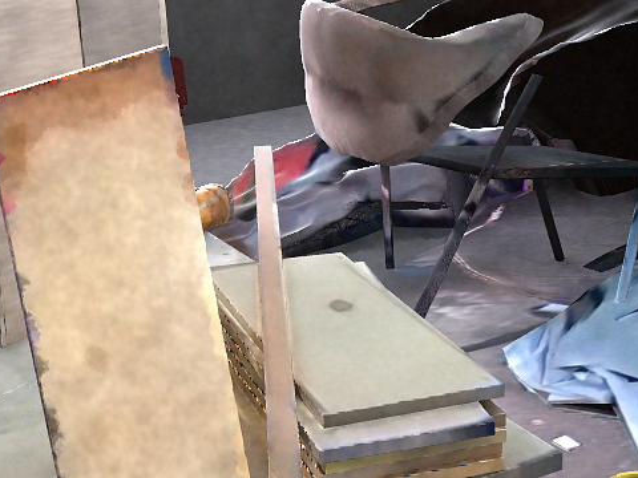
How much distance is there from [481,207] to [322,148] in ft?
1.593

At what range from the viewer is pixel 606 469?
2.221m

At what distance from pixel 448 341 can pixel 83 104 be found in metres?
0.417

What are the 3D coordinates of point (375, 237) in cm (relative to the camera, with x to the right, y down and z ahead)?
(15.1, -0.5, 350.0)

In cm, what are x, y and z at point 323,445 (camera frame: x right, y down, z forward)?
(0.4, 17.1, 108.1)

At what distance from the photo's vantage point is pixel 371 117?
2.609 metres

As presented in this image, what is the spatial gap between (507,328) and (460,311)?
0.146 m

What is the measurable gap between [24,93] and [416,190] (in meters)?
2.478

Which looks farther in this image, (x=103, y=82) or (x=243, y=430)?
(x=243, y=430)

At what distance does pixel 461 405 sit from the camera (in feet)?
3.737

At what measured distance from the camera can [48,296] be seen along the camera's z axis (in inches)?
40.07

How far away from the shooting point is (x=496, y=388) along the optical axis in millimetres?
1146

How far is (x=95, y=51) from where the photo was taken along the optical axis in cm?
154.3

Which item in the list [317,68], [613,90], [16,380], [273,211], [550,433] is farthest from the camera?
[613,90]

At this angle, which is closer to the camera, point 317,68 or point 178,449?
point 178,449

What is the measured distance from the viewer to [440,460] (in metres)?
1.146

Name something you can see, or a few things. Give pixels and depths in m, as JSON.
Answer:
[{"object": "long brown wood strip", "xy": [277, 375], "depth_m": 1.164}, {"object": "plywood board", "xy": [150, 376], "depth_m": 1.036}, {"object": "stacked panels", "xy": [339, 441], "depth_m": 1.087}]

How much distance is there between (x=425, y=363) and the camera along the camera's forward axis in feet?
3.930
